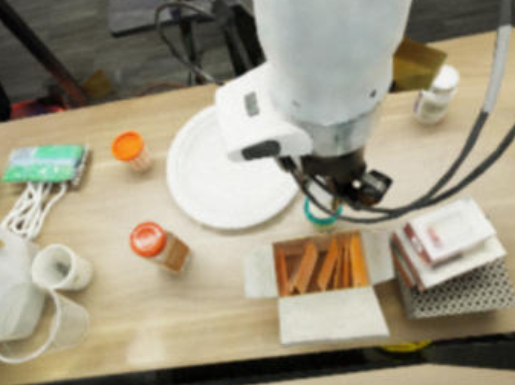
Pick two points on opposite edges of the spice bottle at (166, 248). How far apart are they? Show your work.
Actual size: about 4.7 cm
Opposite edges: (157, 266), (174, 235)
Size in pixels = sqrt((174 - 157)^2 + (266 - 235)^2) = 35 px
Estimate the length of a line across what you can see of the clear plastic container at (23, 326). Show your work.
Actual size: about 9.3 cm
Opposite edges: (24, 282), (45, 354)
Size in pixels = sqrt((45 - 24)^2 + (354 - 282)^2) = 75 px
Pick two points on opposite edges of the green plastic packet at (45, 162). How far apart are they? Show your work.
Actual size: about 13.1 cm
Opposite edges: (7, 161), (83, 163)
Size in pixels = sqrt((83 - 7)^2 + (163 - 161)^2) = 76 px
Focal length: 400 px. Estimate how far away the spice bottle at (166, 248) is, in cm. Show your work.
Distance from the camera = focal length * actual size / size in pixels = 400 * 4.7 / 35 = 53.7 cm
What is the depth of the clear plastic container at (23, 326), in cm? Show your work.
Distance from the camera = focal length * actual size / size in pixels = 400 * 9.3 / 75 = 49.6 cm
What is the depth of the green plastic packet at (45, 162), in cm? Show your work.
Distance from the camera = focal length * actual size / size in pixels = 400 * 13.1 / 76 = 68.9 cm
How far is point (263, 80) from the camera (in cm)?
30.2
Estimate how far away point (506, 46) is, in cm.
20.4
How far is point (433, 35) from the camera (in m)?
1.926
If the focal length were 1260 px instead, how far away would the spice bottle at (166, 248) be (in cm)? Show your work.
Distance from the camera = focal length * actual size / size in pixels = 1260 * 4.7 / 35 = 169.2 cm
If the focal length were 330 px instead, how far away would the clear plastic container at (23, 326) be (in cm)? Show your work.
Distance from the camera = focal length * actual size / size in pixels = 330 * 9.3 / 75 = 40.9 cm
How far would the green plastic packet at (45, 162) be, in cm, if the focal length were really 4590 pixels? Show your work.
Distance from the camera = focal length * actual size / size in pixels = 4590 * 13.1 / 76 = 791.2 cm
